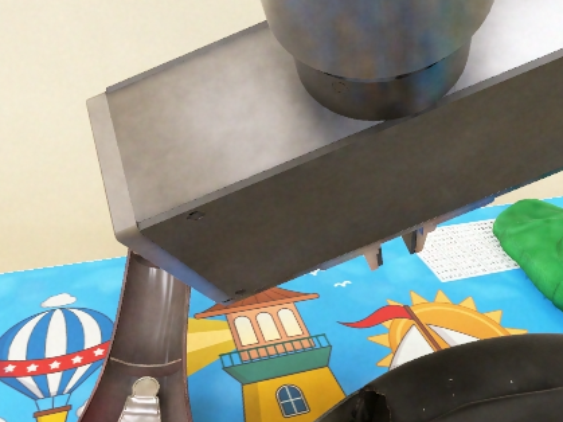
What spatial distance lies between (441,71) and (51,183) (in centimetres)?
41.0

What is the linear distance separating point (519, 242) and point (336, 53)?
37.7 cm

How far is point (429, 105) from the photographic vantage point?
0.118m

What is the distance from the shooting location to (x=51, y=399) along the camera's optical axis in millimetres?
288

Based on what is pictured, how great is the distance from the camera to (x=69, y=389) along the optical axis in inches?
11.59

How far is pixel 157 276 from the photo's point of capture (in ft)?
0.882

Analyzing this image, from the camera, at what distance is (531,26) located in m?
0.121

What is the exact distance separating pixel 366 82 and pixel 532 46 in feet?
0.143

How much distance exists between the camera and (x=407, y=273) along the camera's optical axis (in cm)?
40.3

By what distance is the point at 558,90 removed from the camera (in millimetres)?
131

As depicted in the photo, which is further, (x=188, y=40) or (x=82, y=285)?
(x=188, y=40)

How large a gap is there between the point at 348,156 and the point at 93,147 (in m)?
0.365

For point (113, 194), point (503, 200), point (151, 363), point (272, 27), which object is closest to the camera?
point (272, 27)

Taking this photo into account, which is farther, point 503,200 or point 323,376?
point 503,200

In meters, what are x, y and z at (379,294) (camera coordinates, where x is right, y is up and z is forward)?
(0.071, -0.060, 0.379)

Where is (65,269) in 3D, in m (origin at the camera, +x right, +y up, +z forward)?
(-0.156, -0.042, 0.383)

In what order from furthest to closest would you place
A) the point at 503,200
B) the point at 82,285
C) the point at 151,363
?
1. the point at 503,200
2. the point at 82,285
3. the point at 151,363

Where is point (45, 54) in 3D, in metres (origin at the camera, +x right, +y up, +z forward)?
(-0.178, 0.118, 0.396)

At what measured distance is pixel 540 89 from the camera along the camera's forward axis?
12.7 centimetres

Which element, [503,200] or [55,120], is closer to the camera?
[55,120]

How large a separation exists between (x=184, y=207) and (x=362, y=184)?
0.049m

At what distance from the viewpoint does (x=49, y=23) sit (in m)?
0.386

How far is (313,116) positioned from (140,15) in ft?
1.068
